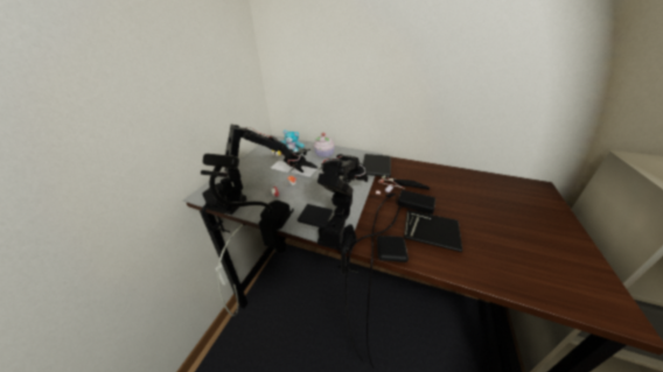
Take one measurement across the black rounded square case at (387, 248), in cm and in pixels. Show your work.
Physical size ~ 7.4 cm
Endpoints: (377, 248), (406, 248)
Apparent size = 406 - 377 = 29 px
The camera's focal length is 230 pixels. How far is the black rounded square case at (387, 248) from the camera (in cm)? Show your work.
Depth = focal length * physical size / apparent size = 230 * 7.4 / 29 = 58.7 cm
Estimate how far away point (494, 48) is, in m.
0.745
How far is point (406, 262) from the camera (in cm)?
58.4
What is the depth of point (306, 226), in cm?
69.0
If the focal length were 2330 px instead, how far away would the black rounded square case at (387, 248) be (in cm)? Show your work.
Depth = focal length * physical size / apparent size = 2330 * 7.4 / 29 = 594.6 cm
